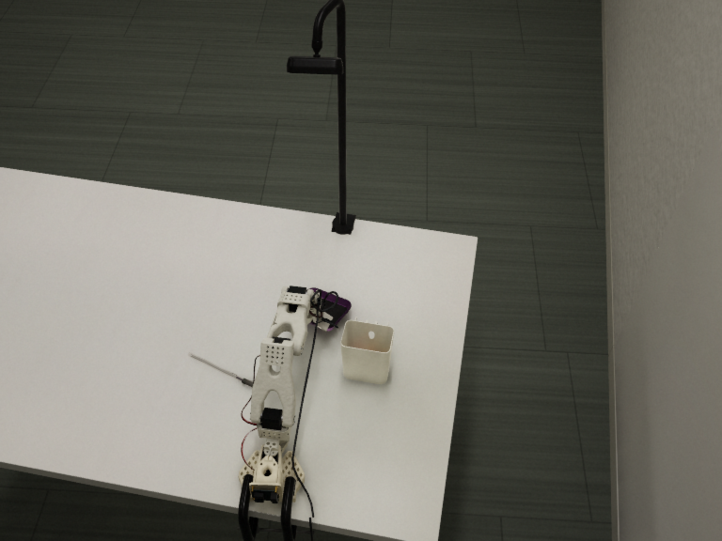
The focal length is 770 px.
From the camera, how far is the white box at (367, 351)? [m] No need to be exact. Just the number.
1.4

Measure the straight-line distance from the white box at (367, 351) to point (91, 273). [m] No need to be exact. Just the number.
0.6

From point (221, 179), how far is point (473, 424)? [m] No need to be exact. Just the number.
1.3

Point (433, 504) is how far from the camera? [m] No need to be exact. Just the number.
1.3

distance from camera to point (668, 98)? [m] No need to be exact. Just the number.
2.1

